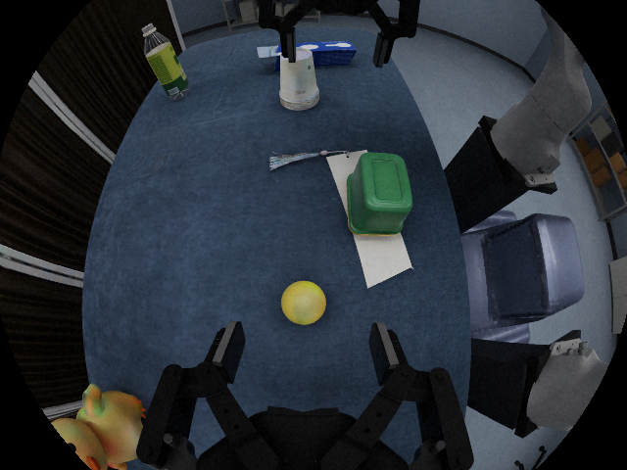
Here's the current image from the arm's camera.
What's the distance to the point at 347,112 from the camera position? Depth: 364 millimetres.
Tell me the distance between the clear bottle at 159,53 and the yellow ball at 302,294. Just about 538 millimetres.
i need the depth for the point at 365,219 Depth: 244 millimetres.
